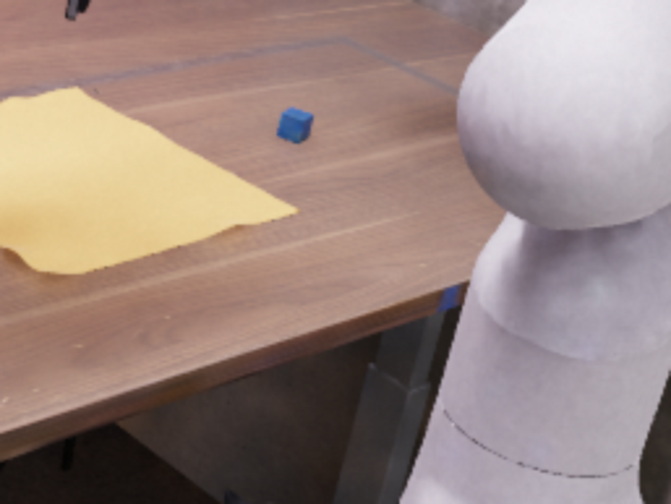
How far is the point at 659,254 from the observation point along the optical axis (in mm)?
838

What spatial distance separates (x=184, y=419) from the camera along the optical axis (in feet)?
8.517

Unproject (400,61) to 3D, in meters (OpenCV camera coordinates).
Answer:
(0.076, -0.222, 1.918)

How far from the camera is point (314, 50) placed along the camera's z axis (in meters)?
1.886

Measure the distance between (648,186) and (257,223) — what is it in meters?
0.725

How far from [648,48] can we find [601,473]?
0.812 ft

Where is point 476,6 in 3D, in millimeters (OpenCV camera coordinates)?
(179, -313, 2105)

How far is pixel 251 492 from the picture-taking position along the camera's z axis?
8.272ft

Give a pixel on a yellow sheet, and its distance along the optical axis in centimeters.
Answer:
(16, 152), 144.2 centimeters

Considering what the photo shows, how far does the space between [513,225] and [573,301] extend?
0.065 meters

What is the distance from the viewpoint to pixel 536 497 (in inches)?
33.39

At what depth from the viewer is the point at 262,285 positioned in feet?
4.308

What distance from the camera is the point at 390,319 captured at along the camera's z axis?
134.3 cm

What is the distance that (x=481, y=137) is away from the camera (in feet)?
2.391

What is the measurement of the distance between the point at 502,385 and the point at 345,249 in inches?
22.98
